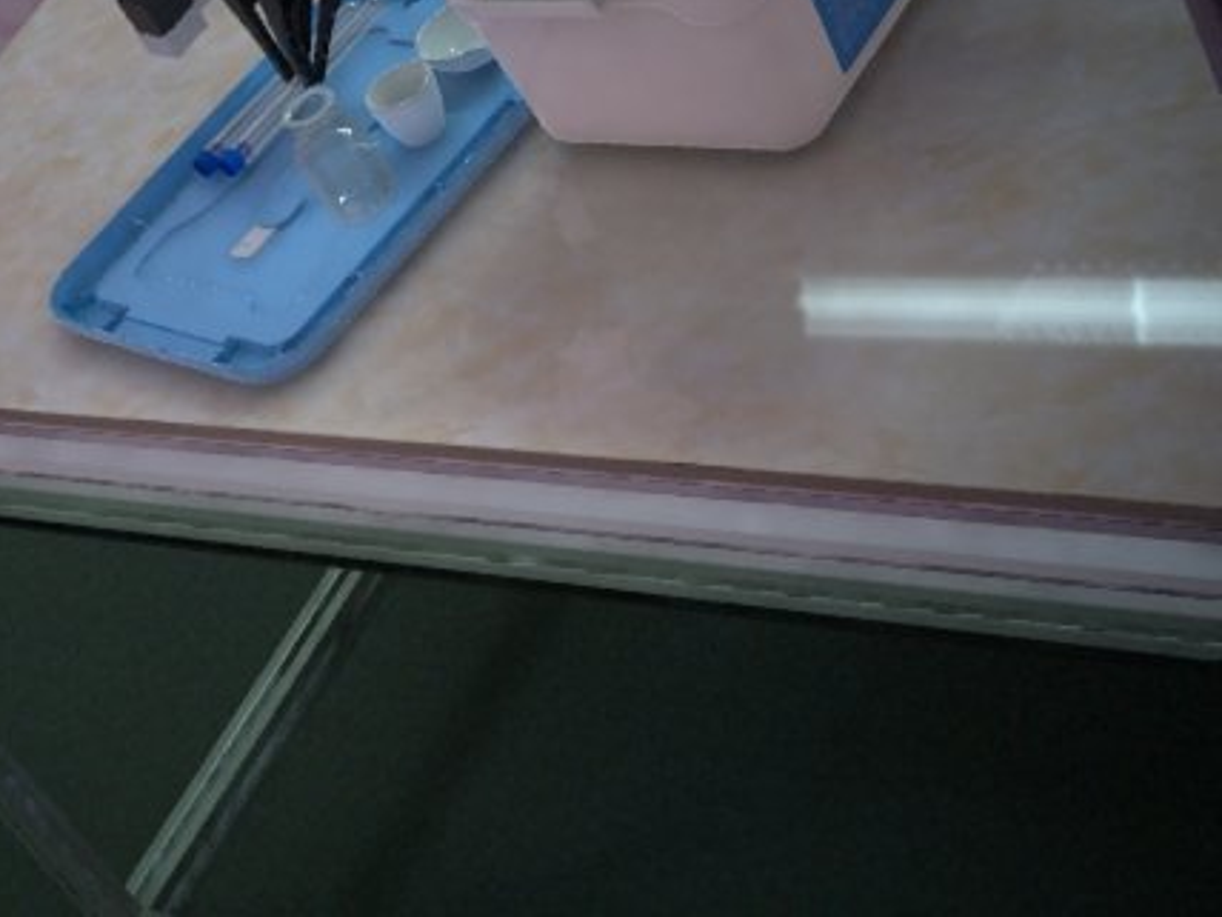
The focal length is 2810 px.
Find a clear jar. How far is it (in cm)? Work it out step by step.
Position in the image: (349, 178)
Opposite edges: (299, 95), (378, 219)
Apparent size = sqrt((378 - 299)^2 + (219 - 95)^2) = 147 px
Real size ≈ 8.6 cm
Distance = focal length * real size / apparent size = 2810 * 8.6 / 147 = 164.4 cm
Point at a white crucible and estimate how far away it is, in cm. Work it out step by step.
Position in the image: (415, 115)
Opposite edges: (382, 73), (440, 131)
Apparent size = sqrt((440 - 382)^2 + (131 - 73)^2) = 82 px
Real size ≈ 5.2 cm
Distance = focal length * real size / apparent size = 2810 * 5.2 / 82 = 178.2 cm
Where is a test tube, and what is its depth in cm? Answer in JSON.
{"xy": [292, 92], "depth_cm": 176.0}
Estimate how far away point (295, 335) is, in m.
1.607
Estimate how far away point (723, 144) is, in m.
1.533
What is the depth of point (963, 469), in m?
1.284
